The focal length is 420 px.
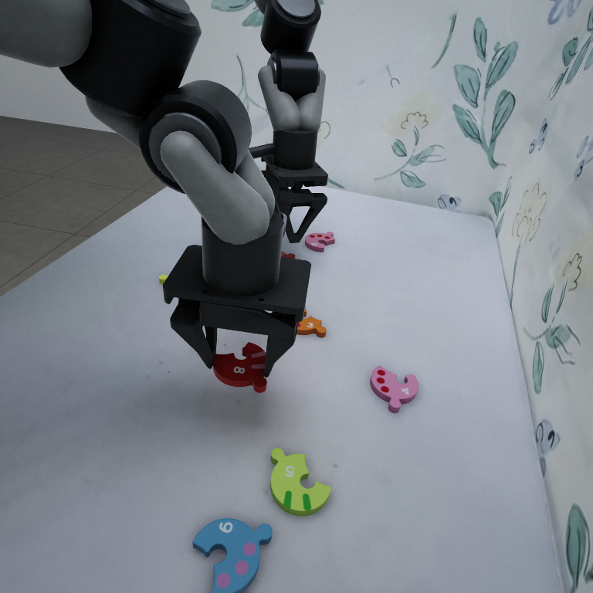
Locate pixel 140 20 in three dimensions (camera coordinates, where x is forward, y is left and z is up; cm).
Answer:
(20.6, 7.5, 13.4)

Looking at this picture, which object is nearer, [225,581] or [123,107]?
[123,107]

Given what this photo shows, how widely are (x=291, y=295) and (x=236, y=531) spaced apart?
0.175 metres

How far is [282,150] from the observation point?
1.738 ft

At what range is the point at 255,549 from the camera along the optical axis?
297 millimetres

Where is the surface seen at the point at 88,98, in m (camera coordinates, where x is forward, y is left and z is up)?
(0.248, 0.121, 0.115)

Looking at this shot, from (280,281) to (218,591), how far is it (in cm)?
21.0

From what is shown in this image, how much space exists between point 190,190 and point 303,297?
0.109 meters

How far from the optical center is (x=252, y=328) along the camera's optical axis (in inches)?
12.16

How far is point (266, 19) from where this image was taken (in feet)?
1.646

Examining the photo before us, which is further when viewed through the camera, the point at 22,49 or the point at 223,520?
the point at 223,520

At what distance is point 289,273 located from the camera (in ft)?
1.077

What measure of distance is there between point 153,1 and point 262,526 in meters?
0.332

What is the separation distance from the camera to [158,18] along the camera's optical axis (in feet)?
0.683

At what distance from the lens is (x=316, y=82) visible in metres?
0.513

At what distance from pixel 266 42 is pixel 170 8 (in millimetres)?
350

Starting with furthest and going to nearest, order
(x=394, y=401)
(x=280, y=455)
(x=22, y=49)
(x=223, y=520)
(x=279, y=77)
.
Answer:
(x=279, y=77) > (x=394, y=401) > (x=280, y=455) > (x=223, y=520) > (x=22, y=49)

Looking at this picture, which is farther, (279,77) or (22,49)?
(279,77)

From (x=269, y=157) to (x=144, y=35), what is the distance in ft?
1.216

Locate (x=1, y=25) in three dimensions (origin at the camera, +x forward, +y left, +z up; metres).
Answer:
(0.184, 0.128, 0.117)

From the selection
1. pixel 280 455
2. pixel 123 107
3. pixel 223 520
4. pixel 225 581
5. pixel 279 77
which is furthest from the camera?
pixel 279 77

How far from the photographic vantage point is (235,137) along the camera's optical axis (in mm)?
242

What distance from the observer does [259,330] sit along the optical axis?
309mm
